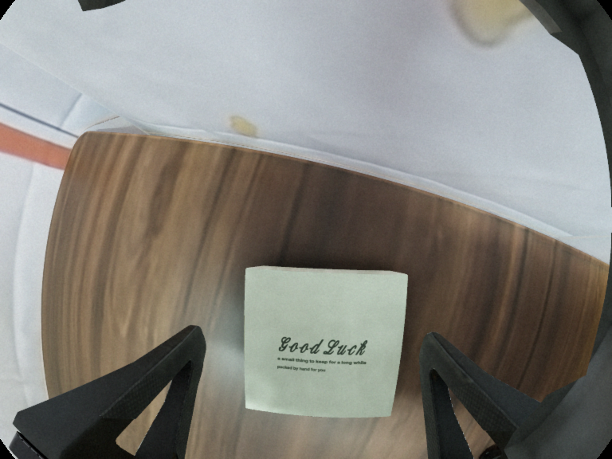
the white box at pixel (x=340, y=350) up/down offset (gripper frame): down 1.7 centimeters
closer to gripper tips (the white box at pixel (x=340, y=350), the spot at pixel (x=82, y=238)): the white box
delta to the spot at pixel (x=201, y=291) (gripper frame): left 7.4 centimeters, then down 2.2 centimeters, then forward 5.3 centimeters
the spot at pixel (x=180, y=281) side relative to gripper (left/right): left
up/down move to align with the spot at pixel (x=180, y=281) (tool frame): down 1.8 centimeters
